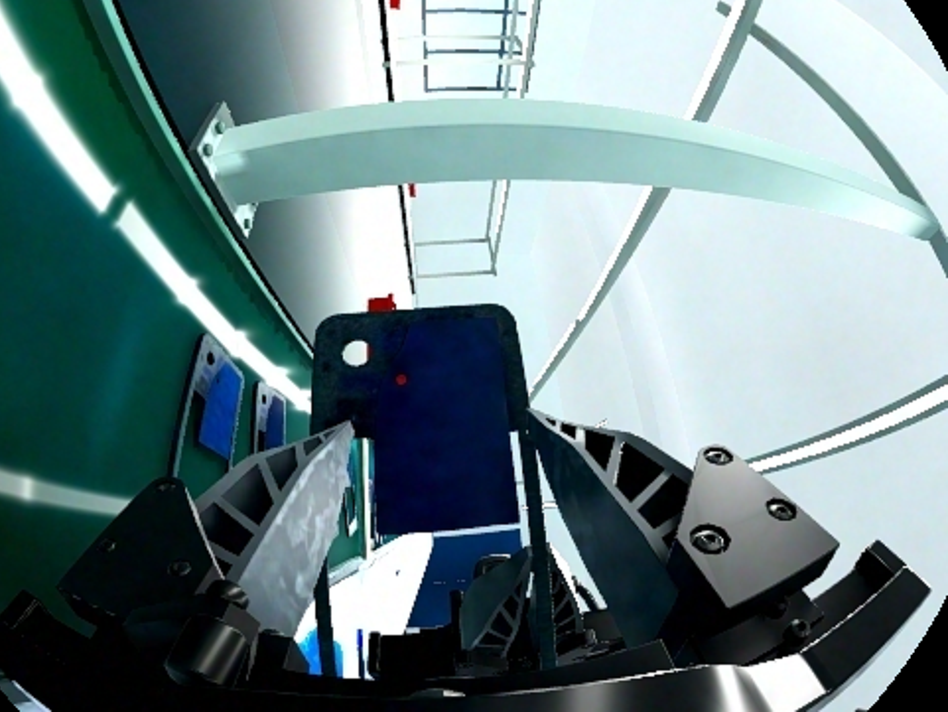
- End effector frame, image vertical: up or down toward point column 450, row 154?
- Up
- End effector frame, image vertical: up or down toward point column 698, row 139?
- Up
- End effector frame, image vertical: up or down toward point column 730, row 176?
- Up
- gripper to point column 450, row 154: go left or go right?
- Right
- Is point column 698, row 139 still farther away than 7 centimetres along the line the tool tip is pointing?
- Yes
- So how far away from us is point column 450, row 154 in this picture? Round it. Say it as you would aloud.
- Twenty-six centimetres
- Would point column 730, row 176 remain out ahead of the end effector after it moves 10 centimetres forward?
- Yes
